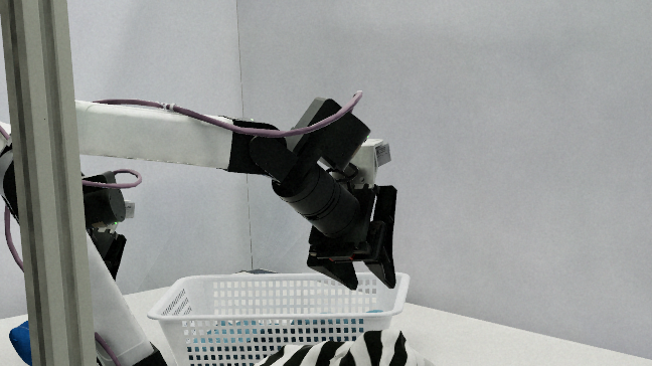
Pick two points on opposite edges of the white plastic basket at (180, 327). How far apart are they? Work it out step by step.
Physical span ≈ 31.4 cm
Edges: (161, 328), (390, 324)
Apparent span = sqrt((390 - 161)^2 + (328 - 324)^2) = 229 px
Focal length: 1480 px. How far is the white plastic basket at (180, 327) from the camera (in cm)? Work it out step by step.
Depth = focal length * physical span / apparent span = 1480 * 31.4 / 229 = 202.9 cm
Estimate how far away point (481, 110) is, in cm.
234.3
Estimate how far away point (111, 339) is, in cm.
160.8
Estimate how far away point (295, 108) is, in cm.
271.5
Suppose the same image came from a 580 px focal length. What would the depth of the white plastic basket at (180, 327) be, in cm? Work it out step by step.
Depth = focal length * physical span / apparent span = 580 * 31.4 / 229 = 79.5 cm
